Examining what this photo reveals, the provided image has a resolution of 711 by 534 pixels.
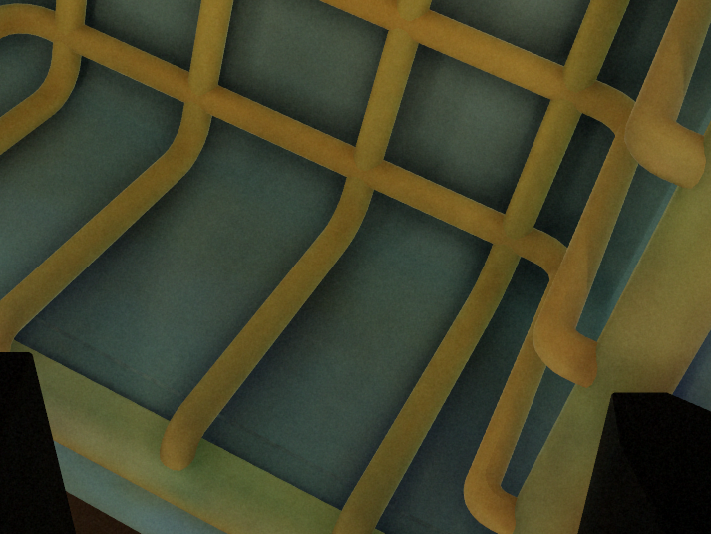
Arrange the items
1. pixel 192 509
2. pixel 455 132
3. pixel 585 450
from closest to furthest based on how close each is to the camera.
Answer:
pixel 585 450 < pixel 192 509 < pixel 455 132

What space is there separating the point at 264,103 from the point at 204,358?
4.7 centimetres

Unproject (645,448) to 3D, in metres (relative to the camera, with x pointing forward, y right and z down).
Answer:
(0.094, 0.023, 0.014)

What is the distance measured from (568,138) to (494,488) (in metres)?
0.05

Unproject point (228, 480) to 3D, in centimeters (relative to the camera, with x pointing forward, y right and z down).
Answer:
(14.8, -1.6, 2.7)

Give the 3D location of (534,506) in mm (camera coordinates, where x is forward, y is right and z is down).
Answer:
(127, 19, 26)

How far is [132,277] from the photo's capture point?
17.1 centimetres

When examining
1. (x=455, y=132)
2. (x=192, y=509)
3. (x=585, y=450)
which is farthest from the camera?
(x=455, y=132)

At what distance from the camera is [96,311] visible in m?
0.17

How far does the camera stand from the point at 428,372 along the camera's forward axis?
6.38 inches

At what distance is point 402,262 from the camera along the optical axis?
0.608ft

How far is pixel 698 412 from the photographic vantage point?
99 millimetres

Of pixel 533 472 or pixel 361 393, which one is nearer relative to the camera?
pixel 533 472

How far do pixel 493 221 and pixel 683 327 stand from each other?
67mm

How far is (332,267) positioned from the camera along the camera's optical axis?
18.1cm

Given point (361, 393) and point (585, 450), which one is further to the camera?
point (361, 393)

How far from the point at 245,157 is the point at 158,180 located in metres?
0.02

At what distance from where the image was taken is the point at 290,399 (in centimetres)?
16.2

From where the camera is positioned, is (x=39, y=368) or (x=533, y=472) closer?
(x=533, y=472)

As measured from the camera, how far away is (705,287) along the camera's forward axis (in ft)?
0.34

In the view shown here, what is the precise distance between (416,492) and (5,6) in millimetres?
99

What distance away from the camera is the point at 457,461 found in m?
0.16

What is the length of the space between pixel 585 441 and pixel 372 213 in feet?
0.26
